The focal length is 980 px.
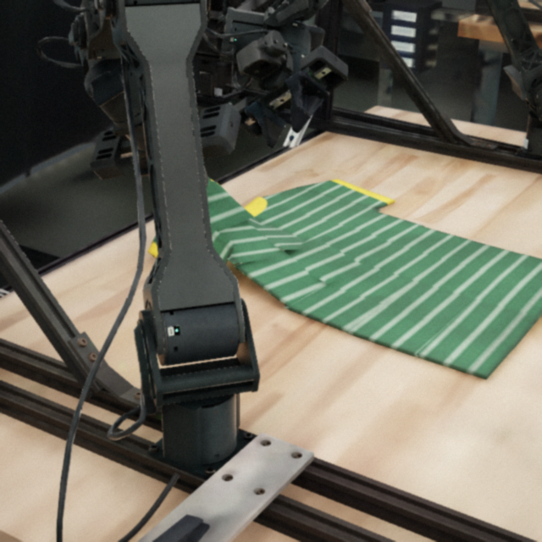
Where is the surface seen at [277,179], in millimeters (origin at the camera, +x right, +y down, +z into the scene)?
(9, -135, 1439)

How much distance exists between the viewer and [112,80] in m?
1.011

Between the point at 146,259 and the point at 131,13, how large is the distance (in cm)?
47.4

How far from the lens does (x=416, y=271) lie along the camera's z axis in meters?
1.151

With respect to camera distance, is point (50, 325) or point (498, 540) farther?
point (50, 325)

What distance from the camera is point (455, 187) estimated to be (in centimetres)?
142.4

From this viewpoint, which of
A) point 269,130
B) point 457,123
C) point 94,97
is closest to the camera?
point 94,97

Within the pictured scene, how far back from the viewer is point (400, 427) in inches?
34.22

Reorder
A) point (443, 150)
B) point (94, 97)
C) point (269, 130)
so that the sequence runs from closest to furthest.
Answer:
1. point (94, 97)
2. point (269, 130)
3. point (443, 150)

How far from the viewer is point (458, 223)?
4.272 feet

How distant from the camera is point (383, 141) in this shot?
1605 millimetres

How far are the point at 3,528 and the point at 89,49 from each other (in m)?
0.484

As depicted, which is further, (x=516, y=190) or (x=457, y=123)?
(x=457, y=123)

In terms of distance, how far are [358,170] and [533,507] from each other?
2.588 feet

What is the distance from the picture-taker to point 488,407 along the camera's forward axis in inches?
35.47

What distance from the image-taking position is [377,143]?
5.259 feet

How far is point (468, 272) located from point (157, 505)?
0.544m

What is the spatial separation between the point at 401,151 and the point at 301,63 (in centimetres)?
30.5

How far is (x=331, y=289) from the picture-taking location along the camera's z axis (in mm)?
1103

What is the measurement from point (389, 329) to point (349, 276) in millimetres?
130

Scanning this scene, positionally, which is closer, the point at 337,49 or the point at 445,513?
the point at 445,513

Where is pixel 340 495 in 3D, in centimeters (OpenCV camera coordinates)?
(5.4, 17.7, 76.9)

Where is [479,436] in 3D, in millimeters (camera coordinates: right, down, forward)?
(184, 146, 859)
